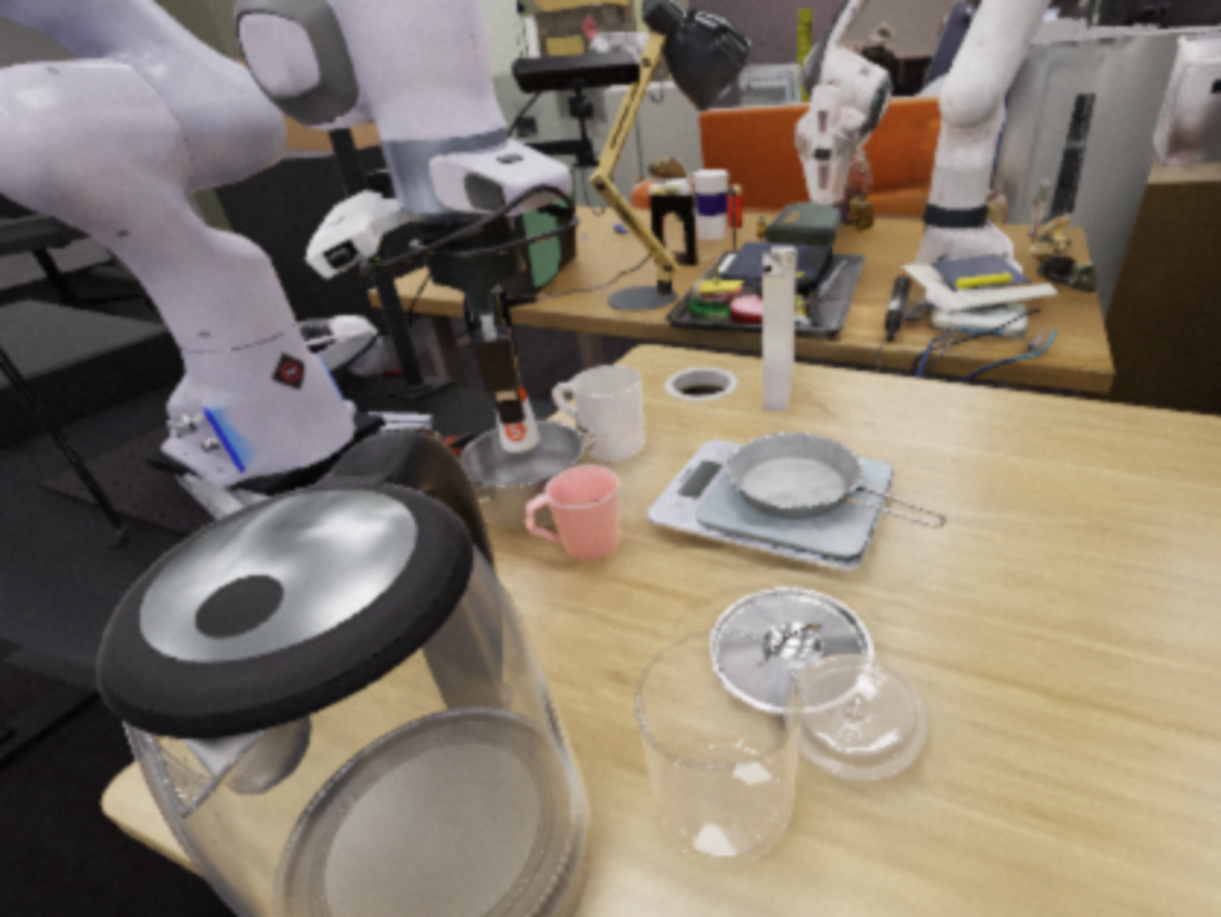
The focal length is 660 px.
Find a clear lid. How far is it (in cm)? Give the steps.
Pixel: (860, 731)
Endpoints: (863, 654), (863, 782)
Size in pixels = 782 - 654 = 128 px
Real size: about 8.2 cm
Distance from the camera = focal length * real size / size in pixels = 660 * 8.2 / 128 = 42.3 cm
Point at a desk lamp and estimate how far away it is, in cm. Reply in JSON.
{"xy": [708, 56], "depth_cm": 114.7}
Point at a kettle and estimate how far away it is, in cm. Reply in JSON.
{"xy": [293, 673], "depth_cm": 20.2}
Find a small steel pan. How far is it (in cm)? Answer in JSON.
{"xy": [828, 465], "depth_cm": 63.5}
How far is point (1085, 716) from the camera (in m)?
0.435
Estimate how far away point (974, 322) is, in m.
1.149
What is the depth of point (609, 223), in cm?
194.3
